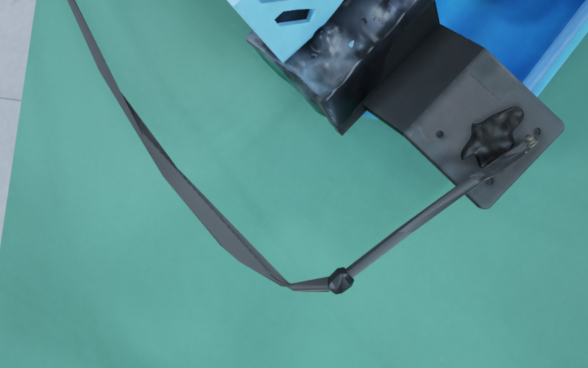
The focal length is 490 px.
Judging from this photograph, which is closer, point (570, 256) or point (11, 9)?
point (570, 256)

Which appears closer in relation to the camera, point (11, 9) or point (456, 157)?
point (456, 157)

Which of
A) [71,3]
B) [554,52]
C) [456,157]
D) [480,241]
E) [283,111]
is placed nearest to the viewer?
[456,157]

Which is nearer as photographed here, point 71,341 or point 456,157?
point 456,157

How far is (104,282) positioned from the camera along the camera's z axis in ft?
1.281

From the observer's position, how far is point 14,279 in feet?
1.336

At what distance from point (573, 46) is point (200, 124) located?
9.78 inches

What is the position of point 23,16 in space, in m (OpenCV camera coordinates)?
(-0.708, -0.439, 1.268)

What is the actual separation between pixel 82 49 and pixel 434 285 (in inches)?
12.89

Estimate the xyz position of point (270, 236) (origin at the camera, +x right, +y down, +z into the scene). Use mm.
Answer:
(-17, 39, 362)

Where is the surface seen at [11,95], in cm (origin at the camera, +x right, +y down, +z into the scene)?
(-74.4, -23.1, 127.7)

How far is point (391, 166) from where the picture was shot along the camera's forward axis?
0.344 meters

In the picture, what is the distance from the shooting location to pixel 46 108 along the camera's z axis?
0.400 metres

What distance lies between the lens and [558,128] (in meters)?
0.199

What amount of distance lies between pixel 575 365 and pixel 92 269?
35.7 cm

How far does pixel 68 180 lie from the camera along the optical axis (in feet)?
1.300

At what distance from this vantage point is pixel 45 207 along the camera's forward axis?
401 millimetres

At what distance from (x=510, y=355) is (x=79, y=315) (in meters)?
0.326

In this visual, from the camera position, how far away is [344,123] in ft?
0.685

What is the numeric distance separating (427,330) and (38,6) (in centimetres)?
39.7

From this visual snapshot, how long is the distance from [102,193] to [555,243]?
33.4 cm

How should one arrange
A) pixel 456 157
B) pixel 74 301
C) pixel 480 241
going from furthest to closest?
1. pixel 74 301
2. pixel 480 241
3. pixel 456 157

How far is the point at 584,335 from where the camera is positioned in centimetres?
32.0
